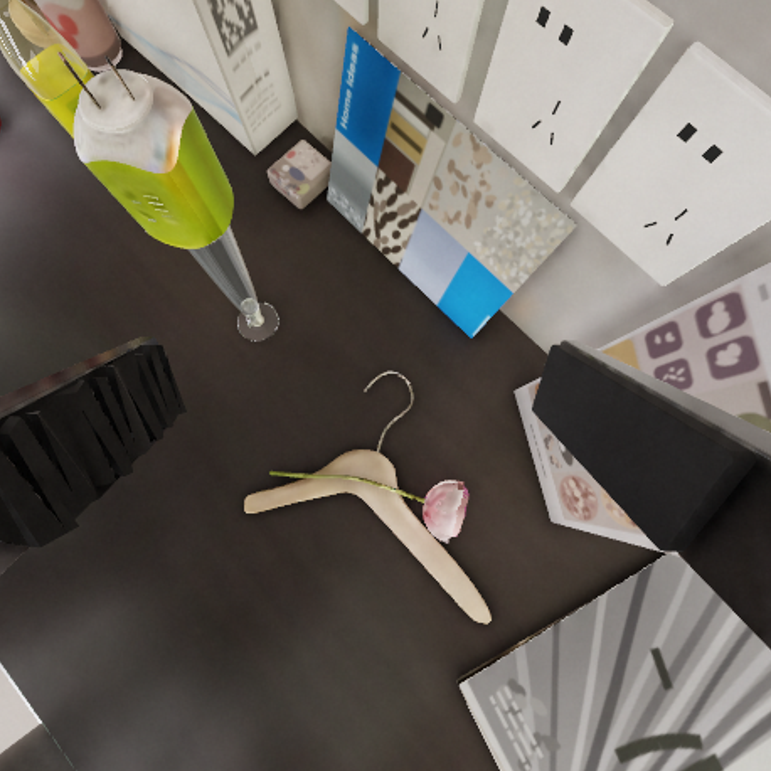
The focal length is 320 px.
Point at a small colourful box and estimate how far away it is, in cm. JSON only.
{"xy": [307, 179], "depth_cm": 36.1}
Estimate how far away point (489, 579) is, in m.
0.318
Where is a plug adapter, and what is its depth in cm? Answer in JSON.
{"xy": [167, 148], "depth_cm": 16.0}
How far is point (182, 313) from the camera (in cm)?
36.0
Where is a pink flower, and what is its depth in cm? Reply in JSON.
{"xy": [448, 497], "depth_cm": 28.3}
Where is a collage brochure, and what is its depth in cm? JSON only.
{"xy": [428, 157], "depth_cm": 27.4}
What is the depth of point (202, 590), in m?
0.318
